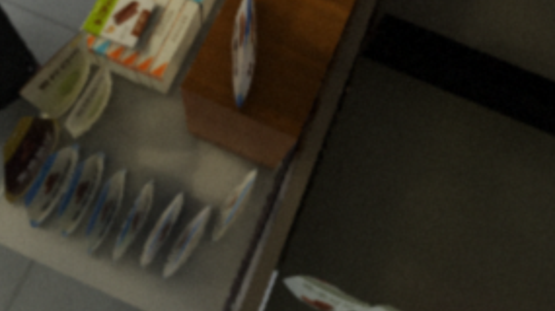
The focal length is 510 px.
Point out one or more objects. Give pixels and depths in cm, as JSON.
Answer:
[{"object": "biscuit box", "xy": [191, 20], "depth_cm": 91.9}, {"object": "snack pouch", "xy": [78, 181], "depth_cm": 81.5}]

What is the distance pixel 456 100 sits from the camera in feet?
3.49

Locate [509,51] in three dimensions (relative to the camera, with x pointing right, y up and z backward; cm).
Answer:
(49.4, 22.9, -110.1)

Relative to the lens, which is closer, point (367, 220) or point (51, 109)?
point (51, 109)

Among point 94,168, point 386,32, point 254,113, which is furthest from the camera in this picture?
point 386,32

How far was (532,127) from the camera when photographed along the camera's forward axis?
3.524ft

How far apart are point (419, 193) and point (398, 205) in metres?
0.05

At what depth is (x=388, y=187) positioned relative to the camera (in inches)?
39.79

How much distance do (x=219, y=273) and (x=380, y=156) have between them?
380 millimetres

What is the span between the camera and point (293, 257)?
0.96 meters

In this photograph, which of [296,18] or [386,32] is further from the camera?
[386,32]

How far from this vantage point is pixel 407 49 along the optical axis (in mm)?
962

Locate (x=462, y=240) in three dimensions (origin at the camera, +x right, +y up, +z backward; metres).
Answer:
(0.344, -0.151, -1.011)

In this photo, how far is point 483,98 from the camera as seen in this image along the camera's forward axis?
1.03m

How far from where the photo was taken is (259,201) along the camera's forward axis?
0.97 meters

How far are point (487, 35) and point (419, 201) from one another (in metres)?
0.40

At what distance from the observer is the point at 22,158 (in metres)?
0.83

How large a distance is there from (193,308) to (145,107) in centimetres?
37.8
